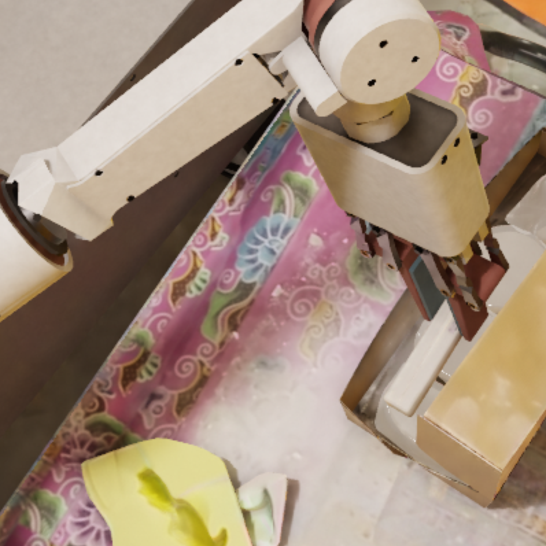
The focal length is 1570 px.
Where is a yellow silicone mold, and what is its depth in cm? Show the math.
Pixel: (170, 523)
Edge pixels: (111, 530), (234, 489)
Size in pixels = √((234 - 111)² + (530 - 489)²) = 130 px
True size ≈ 8.0 cm
Distance = focal length · true size / size in pixels = 1570 · 8.0 / 130 = 96.6 cm
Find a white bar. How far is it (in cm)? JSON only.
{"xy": [424, 362], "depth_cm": 92.1}
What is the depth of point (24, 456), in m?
1.163
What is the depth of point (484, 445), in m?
0.817
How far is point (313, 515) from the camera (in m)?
0.954
